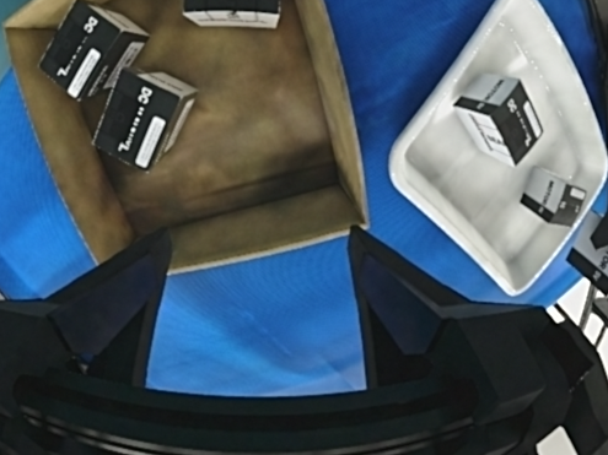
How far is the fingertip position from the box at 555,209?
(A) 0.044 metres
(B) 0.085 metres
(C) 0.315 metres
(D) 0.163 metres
(C) 0.315 metres
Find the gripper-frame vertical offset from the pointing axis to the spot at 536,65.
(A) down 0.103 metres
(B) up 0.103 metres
(B) up 0.103 metres
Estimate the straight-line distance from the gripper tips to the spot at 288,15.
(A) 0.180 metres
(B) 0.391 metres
(A) 0.180 metres
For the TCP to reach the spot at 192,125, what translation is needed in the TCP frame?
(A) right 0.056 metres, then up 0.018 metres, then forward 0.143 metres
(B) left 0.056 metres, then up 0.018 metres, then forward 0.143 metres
(B) left 0.056 metres, then up 0.018 metres, then forward 0.143 metres
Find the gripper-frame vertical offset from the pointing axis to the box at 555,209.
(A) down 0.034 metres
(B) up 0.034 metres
(A) down 0.034 metres
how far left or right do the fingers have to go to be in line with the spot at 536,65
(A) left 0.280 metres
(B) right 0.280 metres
(B) right 0.280 metres
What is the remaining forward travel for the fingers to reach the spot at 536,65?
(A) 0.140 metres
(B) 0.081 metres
(A) 0.140 metres
